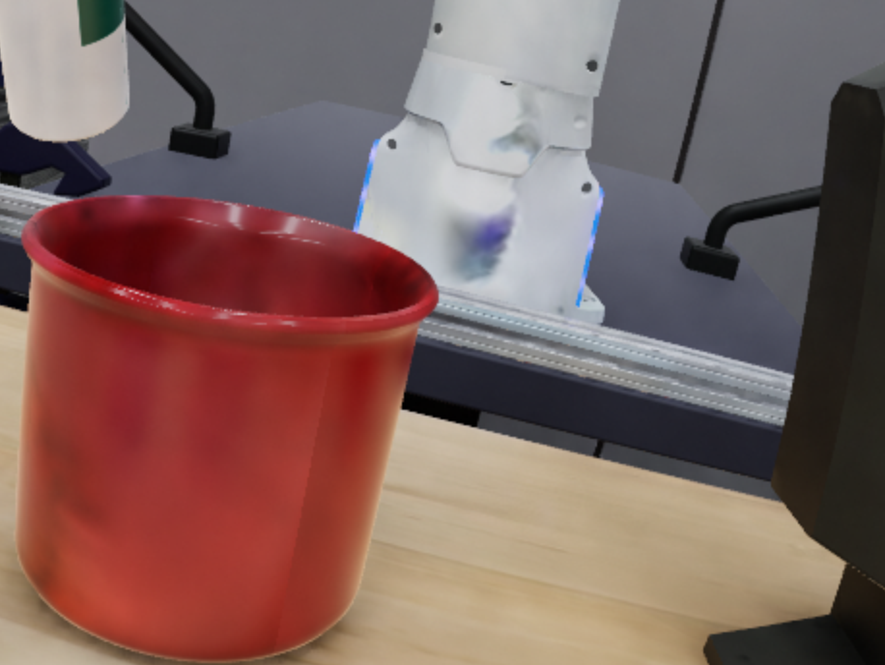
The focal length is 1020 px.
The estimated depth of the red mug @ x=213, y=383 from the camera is 17.9cm.
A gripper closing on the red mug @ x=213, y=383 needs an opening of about 7.7cm.
